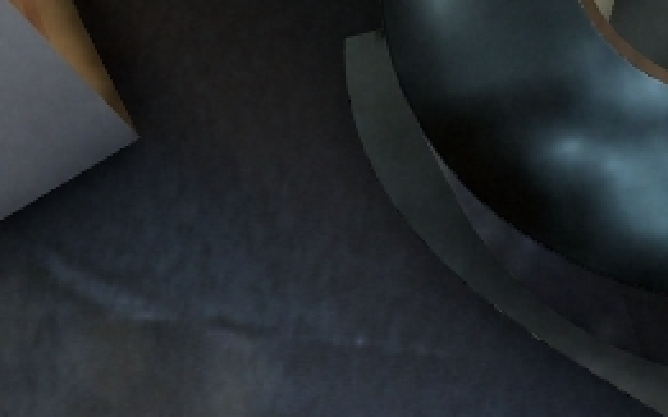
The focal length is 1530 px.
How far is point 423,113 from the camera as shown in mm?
286

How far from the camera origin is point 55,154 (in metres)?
0.35

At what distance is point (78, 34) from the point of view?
0.35 metres

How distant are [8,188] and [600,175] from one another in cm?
14.3

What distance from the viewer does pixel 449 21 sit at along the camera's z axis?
0.29 meters

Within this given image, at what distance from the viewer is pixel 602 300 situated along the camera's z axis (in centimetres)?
27.7

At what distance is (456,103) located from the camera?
285mm

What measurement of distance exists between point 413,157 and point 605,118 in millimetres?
67

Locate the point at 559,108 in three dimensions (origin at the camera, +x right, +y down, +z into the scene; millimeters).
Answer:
(41, -18, 278)

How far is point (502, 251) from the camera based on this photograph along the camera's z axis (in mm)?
300

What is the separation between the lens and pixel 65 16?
353 mm

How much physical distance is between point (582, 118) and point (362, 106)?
0.07 m

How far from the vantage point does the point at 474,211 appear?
29.1 centimetres

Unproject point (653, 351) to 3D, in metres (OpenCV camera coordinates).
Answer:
(0.062, 0.028, 0.291)

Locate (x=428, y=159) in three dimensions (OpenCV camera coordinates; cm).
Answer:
(2.0, -1.1, 33.2)
